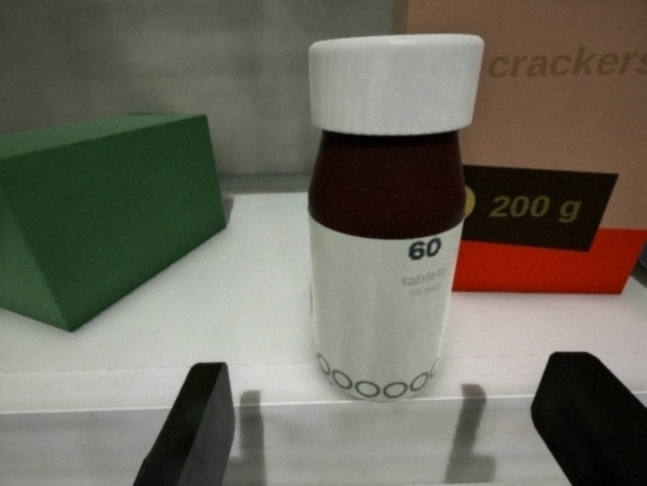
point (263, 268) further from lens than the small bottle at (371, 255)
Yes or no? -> yes
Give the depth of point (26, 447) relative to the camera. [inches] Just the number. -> 5.2
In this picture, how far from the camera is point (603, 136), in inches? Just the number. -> 5.4
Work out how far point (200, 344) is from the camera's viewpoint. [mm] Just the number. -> 150
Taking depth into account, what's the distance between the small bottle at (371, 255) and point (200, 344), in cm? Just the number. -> 9.7
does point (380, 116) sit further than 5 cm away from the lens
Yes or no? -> yes
